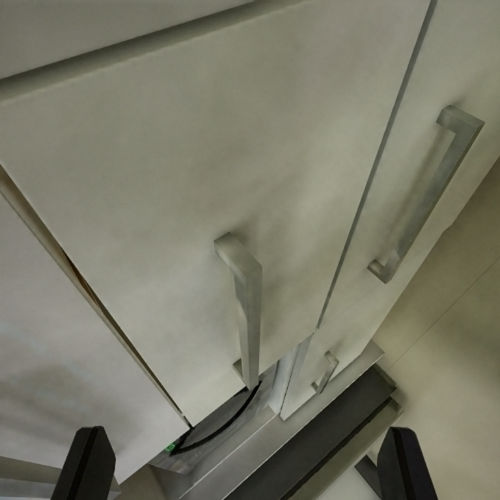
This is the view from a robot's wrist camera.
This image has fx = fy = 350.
The spot at (444, 60) appears at a camera distance of 0.237m.
The remaining forward travel before the fingers are even with the spot at (27, 82) is 0.052m.
With respect to the gripper tips, the lateral displacement of the spot at (27, 82) is 0.065m left.
Compared with the fingertips, the spot at (144, 304) sits off to the side by 0.061m left.
